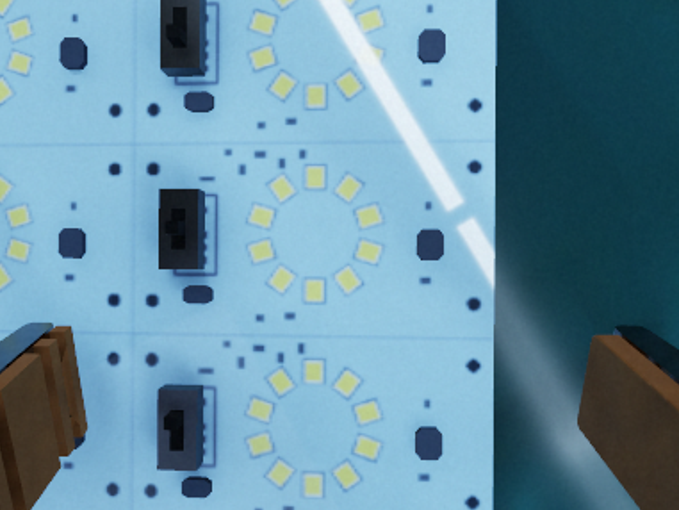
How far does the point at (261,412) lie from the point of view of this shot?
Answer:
About 8.6 centimeters.
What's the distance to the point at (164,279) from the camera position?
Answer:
About 8.7 centimeters.
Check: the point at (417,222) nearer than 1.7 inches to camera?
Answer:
No.
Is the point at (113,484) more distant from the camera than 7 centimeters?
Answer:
Yes.
